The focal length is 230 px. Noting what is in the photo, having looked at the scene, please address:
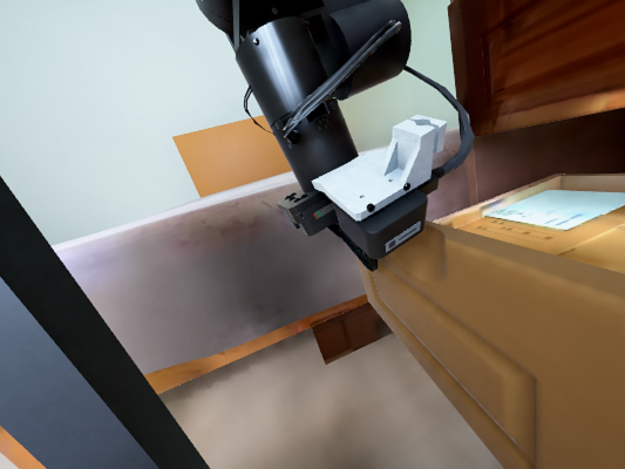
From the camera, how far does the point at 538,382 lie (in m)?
0.090

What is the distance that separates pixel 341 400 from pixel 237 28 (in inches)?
25.08

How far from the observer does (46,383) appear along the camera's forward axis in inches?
6.14

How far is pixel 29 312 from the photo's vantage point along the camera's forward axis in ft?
0.483

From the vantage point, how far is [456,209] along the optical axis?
0.531m

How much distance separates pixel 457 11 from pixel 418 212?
32.7cm

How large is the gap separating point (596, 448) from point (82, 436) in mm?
274

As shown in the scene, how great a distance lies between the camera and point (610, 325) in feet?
0.192

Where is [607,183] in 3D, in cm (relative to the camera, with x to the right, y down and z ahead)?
(41.2, -7.0, 26.7)

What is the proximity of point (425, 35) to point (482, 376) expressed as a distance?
52.35 inches

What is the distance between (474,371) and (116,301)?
1.860 ft

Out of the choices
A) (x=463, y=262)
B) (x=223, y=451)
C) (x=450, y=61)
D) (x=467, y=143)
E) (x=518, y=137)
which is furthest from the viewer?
(x=450, y=61)

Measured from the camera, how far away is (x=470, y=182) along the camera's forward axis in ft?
1.124

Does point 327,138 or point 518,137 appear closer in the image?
point 327,138

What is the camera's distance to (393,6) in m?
0.162

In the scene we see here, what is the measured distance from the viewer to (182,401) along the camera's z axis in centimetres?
69.0

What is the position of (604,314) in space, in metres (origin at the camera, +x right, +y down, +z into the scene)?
(0.090, 0.025, 0.059)

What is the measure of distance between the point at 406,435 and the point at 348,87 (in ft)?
1.837

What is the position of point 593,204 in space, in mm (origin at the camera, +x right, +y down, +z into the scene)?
(343, -36, 236)

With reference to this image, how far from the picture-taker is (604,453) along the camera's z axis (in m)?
0.072

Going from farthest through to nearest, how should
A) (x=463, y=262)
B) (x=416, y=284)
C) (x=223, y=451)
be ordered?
1. (x=223, y=451)
2. (x=416, y=284)
3. (x=463, y=262)

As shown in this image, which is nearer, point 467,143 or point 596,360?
point 596,360

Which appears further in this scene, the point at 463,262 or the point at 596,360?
the point at 463,262
